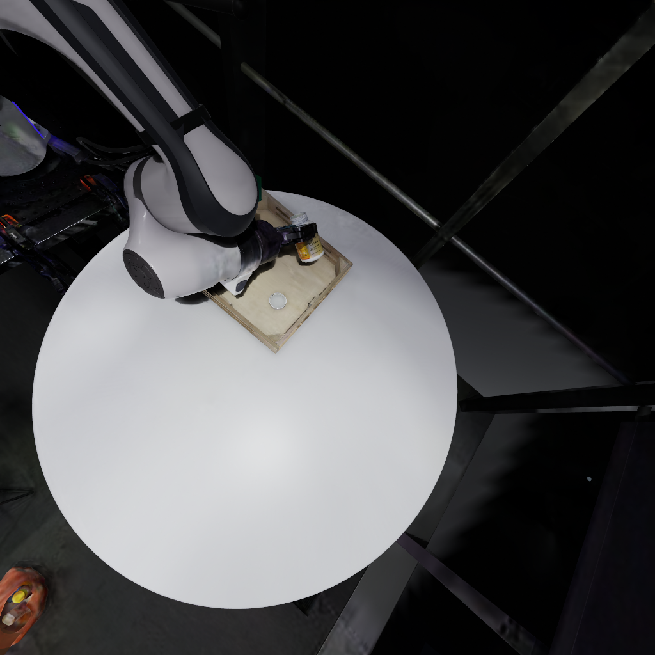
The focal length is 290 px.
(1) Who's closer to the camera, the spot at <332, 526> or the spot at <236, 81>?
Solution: The spot at <332, 526>.
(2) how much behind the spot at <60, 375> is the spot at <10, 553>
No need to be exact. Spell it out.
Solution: Sixty-seven centimetres.
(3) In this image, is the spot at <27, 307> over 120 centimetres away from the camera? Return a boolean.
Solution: True
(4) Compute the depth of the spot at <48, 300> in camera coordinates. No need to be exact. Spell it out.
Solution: One hundred fifty-four centimetres.
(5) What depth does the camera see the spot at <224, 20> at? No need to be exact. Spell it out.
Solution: Ninety-six centimetres.
